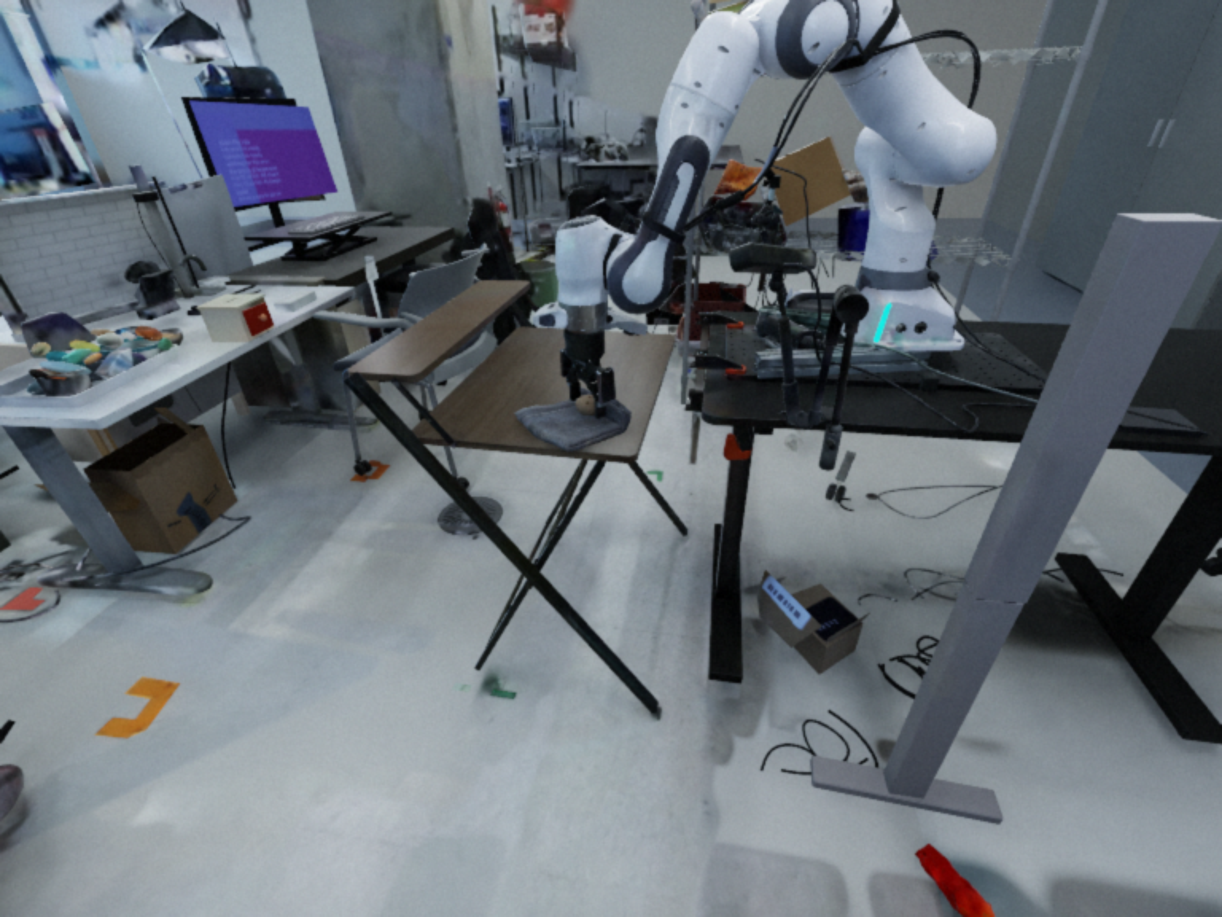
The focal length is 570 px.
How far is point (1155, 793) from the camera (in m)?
1.172
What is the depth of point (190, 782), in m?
1.241
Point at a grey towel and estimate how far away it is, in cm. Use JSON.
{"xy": [562, 414], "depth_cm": 109.2}
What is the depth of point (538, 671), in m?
1.465
